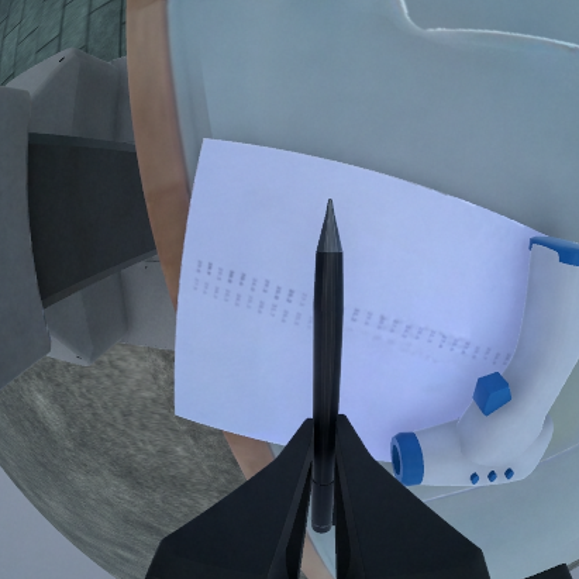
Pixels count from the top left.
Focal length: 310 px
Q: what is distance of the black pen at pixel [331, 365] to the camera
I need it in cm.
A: 9
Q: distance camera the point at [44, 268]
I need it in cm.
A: 16
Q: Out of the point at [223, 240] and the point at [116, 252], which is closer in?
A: point at [223, 240]
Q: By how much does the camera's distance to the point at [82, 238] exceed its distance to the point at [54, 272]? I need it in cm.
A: 3
